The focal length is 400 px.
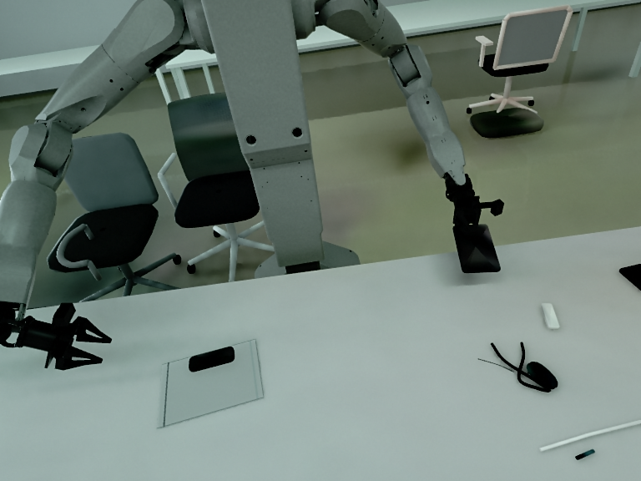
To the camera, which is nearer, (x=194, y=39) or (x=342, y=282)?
(x=194, y=39)

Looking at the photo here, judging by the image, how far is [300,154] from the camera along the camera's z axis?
3.599ft

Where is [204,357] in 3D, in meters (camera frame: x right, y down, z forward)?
(-0.290, 0.294, 1.001)

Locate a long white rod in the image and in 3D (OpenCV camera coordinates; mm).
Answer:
[620, 427], at (575, 357, 765)

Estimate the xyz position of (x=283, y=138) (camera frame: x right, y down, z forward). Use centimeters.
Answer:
(-9.6, -26.4, 102.9)

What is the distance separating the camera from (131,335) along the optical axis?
3.632ft

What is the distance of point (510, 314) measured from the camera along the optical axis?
1.01 m

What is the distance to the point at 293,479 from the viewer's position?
0.77m

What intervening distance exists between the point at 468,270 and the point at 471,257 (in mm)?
45

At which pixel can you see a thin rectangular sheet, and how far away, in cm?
(186,402), 92.2 cm

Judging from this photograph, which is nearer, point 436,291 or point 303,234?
point 436,291

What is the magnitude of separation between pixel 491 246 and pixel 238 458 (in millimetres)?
801

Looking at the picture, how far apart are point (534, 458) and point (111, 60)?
4.014ft

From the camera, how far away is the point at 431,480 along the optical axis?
0.74 meters

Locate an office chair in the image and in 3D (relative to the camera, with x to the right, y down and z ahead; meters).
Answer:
(215,202), at (-0.558, -0.202, 2.128)

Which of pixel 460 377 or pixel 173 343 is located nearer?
pixel 460 377

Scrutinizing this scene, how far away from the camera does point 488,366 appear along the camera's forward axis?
0.90 meters

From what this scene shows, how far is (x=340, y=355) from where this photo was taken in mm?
974

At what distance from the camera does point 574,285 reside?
3.456 ft

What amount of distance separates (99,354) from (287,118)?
31.38 inches
